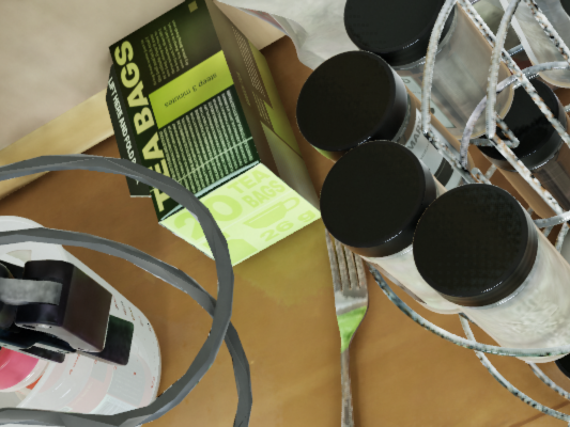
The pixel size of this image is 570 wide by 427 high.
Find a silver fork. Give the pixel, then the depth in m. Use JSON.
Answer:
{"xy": [345, 312], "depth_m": 0.789}

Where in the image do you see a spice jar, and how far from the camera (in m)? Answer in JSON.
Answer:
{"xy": [490, 225], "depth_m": 0.500}

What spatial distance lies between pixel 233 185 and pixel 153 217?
130 millimetres

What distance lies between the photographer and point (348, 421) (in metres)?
0.752

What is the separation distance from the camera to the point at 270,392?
79.6 centimetres

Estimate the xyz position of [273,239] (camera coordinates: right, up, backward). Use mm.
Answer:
(-7, -16, -828)

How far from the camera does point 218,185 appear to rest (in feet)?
2.517

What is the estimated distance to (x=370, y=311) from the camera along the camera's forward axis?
78.4cm

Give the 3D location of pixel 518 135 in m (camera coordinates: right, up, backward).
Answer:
(0.112, 0.038, -0.657)

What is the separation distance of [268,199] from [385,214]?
0.272m

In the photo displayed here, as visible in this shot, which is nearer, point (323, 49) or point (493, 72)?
point (493, 72)

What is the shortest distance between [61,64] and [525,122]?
32.5 centimetres

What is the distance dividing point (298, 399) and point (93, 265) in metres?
0.186

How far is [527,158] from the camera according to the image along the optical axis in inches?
25.74

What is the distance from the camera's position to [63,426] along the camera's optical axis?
0.461 meters

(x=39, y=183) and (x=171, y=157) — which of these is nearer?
(x=171, y=157)

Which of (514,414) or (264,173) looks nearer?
(514,414)

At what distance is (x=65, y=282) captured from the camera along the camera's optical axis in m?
0.566

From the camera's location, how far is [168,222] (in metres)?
0.780
